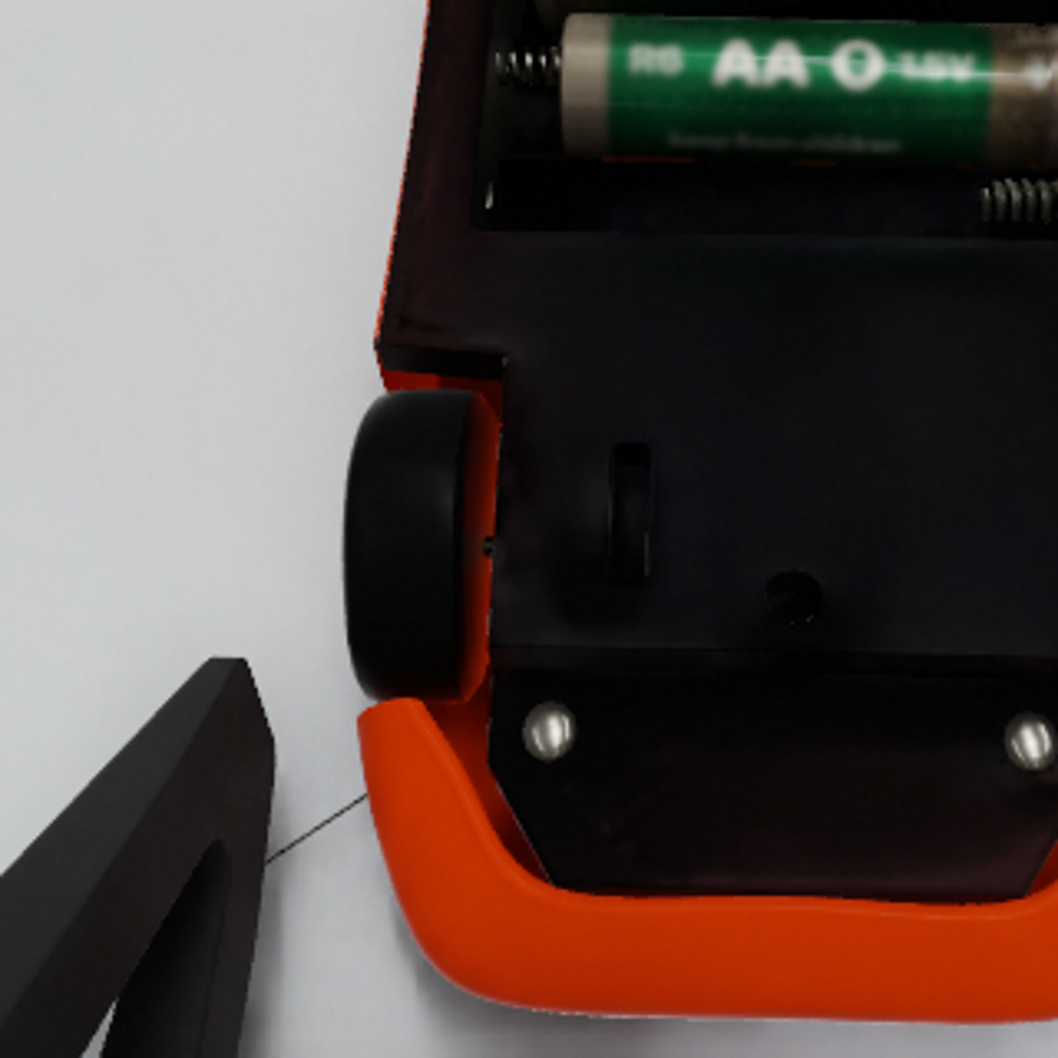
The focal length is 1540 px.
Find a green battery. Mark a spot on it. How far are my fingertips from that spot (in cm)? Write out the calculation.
Where the fingertips would meet: at (767, 684), depth: about 13.4 cm
Green battery: at (1026, 74), depth: about 14.4 cm
Forward = object depth - fingertip depth = 14.4 - 13.4 = 1.0 cm
Right of the fingertips: about 2.5 cm
Down from the fingertips: about -5.6 cm
Total distance = sqrt(forward^2 + right^2 + down^2) = sqrt(1.0^2 + 2.5^2 + (-5.6)^2) = 6.2 cm
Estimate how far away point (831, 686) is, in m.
0.12
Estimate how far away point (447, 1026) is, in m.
0.14
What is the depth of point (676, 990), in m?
0.12
